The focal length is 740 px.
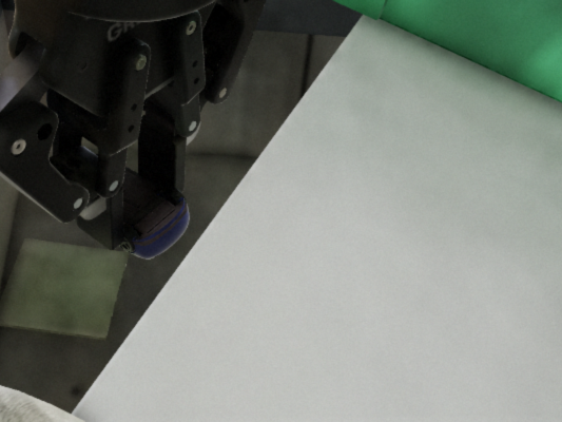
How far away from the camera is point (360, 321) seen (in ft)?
0.471

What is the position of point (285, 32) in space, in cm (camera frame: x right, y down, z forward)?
(0.2, -8.8, 36.7)

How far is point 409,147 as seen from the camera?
0.573 ft

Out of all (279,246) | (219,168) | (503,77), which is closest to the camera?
(279,246)

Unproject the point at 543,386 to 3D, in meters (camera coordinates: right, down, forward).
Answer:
(0.051, 0.034, 0.144)

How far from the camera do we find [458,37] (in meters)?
0.195

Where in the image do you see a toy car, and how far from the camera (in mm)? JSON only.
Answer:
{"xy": [144, 235], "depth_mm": 312}

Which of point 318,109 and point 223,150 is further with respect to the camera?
point 223,150

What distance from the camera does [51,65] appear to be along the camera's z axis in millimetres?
217

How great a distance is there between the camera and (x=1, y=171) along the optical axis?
21.8cm

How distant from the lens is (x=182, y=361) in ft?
0.428

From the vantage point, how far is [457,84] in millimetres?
192

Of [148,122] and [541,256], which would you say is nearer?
[541,256]

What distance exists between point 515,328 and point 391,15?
0.091 metres

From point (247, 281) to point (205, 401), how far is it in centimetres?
2.6

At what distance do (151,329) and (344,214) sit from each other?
0.161 feet

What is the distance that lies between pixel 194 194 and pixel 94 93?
178mm

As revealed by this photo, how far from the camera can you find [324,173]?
0.164 metres
